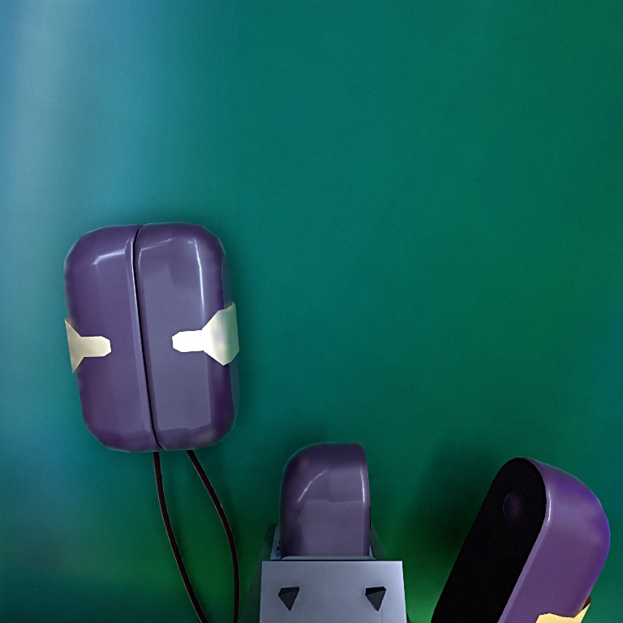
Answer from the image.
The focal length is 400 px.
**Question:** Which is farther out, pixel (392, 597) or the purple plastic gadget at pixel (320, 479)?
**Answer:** purple plastic gadget at pixel (320, 479)

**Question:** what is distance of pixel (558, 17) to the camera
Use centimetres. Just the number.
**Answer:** 18

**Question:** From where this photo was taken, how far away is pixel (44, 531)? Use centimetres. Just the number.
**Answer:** 21

